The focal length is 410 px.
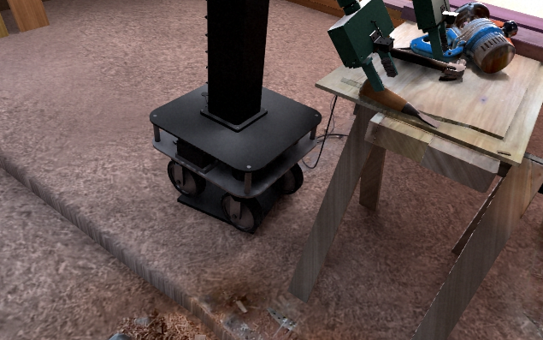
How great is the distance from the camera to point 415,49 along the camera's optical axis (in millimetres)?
1198

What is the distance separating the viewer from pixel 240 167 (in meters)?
1.233

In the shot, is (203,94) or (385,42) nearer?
(385,42)

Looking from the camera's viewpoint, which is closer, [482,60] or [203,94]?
[482,60]

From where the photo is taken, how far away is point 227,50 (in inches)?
48.74

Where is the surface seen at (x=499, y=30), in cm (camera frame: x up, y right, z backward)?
(38.4, 62.8, -112.5)

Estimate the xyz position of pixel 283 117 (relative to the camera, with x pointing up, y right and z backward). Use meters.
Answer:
(0.187, 0.042, -1.468)

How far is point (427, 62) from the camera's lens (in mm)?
1119

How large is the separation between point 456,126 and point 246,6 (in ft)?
2.105

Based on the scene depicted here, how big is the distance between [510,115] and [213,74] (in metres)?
0.853

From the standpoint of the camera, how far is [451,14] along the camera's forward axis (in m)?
1.028

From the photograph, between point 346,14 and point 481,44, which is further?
point 481,44

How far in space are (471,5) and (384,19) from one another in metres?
0.448

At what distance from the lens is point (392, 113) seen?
94.7 cm

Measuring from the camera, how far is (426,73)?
3.651 feet

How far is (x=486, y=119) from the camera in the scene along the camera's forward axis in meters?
0.948

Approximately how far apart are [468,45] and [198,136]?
0.845 m
